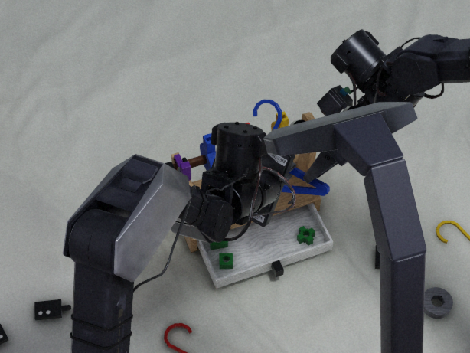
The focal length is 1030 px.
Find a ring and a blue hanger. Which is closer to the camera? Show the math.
Ring: at (430, 294), depth ≈ 166.4 cm
Blue hanger: at (324, 190), depth ≈ 147.8 cm
Depths: 147.8 < 166.4
Closer: blue hanger
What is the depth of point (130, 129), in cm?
186.1
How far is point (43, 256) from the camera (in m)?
1.71
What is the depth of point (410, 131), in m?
1.87
